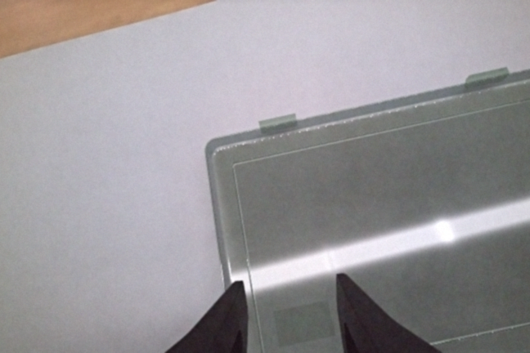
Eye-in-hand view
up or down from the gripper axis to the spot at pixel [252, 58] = Up.
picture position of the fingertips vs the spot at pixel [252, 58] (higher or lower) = Lower.
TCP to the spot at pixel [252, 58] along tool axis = 130mm.
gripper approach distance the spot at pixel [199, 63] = 131mm.
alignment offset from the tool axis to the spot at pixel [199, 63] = 51mm left, 58mm up.
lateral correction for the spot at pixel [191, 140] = 55mm left.
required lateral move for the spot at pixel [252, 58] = Left.
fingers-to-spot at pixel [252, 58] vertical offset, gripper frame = 61mm up.
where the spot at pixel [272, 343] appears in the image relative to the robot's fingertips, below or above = Below.
